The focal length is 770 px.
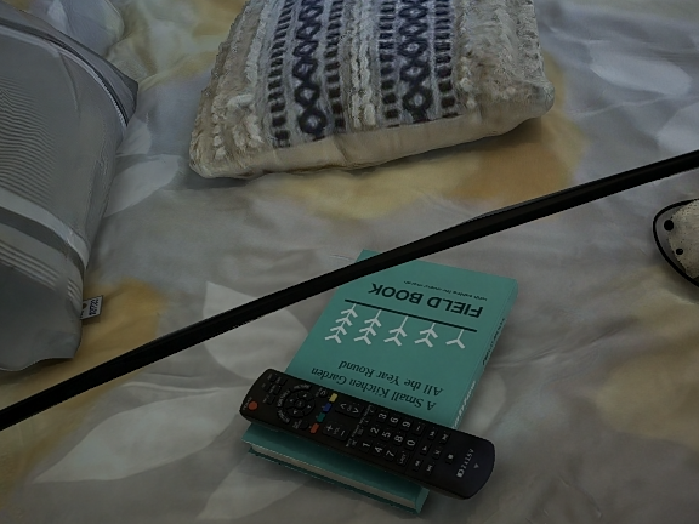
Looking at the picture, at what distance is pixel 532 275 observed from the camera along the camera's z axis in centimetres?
78.7

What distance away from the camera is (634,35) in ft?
3.564

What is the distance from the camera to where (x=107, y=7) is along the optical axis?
1453mm

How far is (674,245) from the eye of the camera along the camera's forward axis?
2.404 feet

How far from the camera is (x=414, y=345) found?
27.13 inches

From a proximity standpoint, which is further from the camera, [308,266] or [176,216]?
[176,216]

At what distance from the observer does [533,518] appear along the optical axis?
586 millimetres

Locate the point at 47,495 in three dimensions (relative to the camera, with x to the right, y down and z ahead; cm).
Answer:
(-27.2, 21.1, 68.9)

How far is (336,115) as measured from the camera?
99.4cm

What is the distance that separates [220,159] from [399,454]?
54.3 cm

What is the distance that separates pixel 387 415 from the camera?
61.3 centimetres

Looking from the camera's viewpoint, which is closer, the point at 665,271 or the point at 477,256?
the point at 665,271

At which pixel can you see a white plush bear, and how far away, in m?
[689, 238], 0.716 m

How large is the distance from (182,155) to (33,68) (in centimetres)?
23.2

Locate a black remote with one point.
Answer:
(390, 431)

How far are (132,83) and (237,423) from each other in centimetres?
76.1

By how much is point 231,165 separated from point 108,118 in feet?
0.618

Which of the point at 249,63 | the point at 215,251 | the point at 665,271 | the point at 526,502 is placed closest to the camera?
the point at 526,502

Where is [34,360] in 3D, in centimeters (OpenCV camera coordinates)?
(-33.3, 10.5, 80.6)
